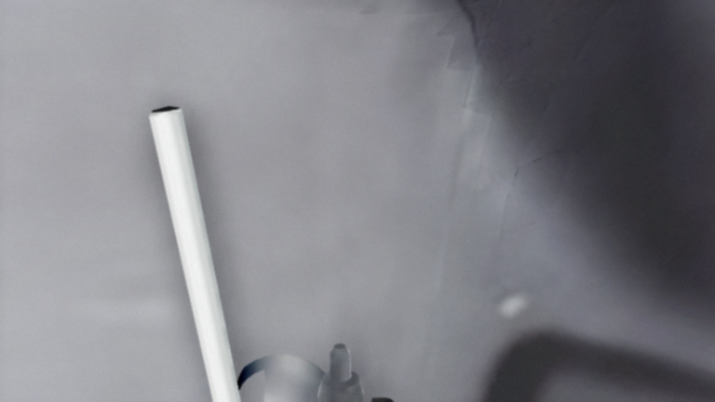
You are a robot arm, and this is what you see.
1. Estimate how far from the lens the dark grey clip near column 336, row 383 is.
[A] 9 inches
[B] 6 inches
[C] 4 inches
[C] 4 inches
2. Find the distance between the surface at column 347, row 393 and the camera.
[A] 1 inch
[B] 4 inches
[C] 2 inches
[B] 4 inches
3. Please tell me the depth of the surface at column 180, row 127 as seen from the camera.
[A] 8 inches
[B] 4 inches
[B] 4 inches
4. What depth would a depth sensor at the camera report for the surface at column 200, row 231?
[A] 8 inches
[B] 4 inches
[B] 4 inches
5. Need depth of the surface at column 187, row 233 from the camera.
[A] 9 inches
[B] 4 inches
[B] 4 inches
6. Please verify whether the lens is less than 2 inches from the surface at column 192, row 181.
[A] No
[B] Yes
[A] No
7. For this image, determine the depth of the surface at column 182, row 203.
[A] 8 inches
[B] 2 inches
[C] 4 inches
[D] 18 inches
[C] 4 inches
